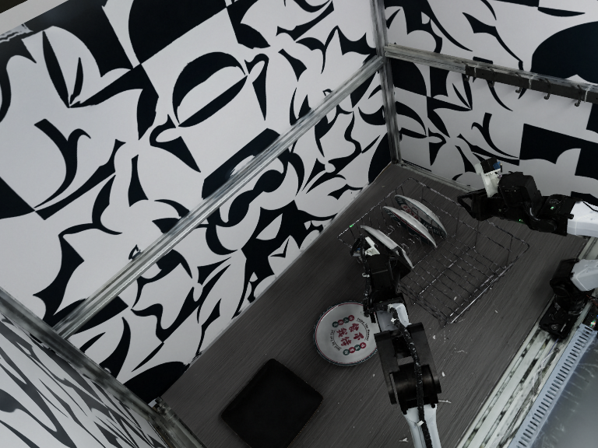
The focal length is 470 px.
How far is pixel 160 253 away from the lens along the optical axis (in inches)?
46.67

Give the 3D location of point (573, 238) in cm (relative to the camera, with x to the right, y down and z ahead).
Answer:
(81.8, 4.3, 135.8)

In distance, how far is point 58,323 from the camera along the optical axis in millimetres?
1091

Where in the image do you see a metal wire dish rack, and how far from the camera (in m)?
[511, 264], 1.219 m

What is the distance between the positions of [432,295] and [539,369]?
1.078 feet

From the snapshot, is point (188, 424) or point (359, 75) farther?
point (359, 75)

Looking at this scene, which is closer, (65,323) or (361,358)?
(65,323)

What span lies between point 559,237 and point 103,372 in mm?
1309

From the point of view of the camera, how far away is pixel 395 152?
1767 millimetres

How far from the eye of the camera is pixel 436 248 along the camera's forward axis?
1.460m

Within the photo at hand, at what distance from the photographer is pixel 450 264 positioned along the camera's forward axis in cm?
137.8

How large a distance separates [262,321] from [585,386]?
87.4 centimetres

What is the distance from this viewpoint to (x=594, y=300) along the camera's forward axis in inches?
47.74

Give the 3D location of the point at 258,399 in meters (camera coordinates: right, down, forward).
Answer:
(-0.107, 0.467, 1.273)

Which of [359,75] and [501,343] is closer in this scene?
[501,343]

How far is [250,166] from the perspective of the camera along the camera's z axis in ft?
4.261

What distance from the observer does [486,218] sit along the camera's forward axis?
1.146 m

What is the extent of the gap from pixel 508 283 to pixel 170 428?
1036 millimetres

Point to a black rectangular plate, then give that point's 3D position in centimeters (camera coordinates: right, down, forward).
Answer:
[290, 399], at (-2.2, 46.0, 125.0)
